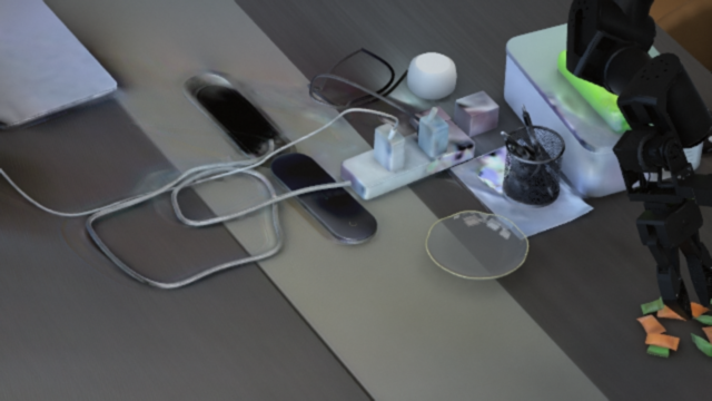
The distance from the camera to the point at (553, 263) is 4.4 m.
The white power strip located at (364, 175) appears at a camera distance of 4.5 m.
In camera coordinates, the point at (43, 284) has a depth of 4.3 m.
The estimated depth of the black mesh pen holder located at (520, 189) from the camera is 4.4 m.
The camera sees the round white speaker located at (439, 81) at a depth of 4.6 m.
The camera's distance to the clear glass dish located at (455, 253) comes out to 4.4 m.
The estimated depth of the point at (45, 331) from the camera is 4.2 m.
